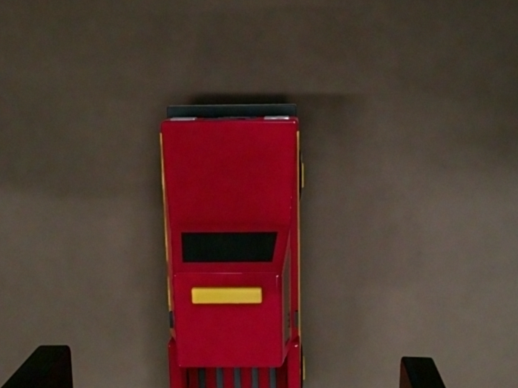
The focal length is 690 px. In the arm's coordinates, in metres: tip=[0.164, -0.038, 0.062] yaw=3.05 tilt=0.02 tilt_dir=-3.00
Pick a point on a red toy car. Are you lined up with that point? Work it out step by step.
Red toy car: at (210, 192)
Spot straight below the gripper: (251, 303)
Gap right in the picture ≈ -0.014 m
Gap up in the picture ≈ 0.030 m
Picture right, in the arm's axes = (cos(yaw), sin(yaw)) = (cos(3.05), sin(3.05)) = (-0.996, 0.091)
Picture up, in the arm's axes = (-sin(yaw), cos(yaw)) = (-0.091, -0.996)
Move = gap right × picture right + gap up × picture up = -0.014 × (-0.996, 0.091) + 0.030 × (-0.091, -0.996) = (0.011, -0.031) m
New position = tip + move = (0.164, -0.038) + (0.011, -0.031) = (0.175, -0.069) m
Length of the move = √(0.011² + (-0.031)²) = 0.033 m
Lined up (within 0.02 m)? 0.033 ≥ 0.02, so no
